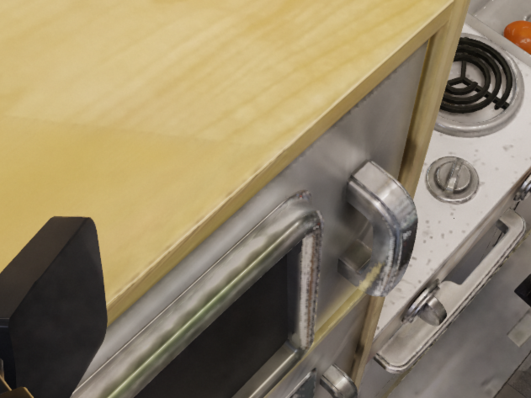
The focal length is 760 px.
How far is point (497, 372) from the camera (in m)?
1.228
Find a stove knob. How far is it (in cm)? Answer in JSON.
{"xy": [455, 181], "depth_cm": 73.1}
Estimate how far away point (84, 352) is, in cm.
12.5
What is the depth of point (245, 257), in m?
0.280
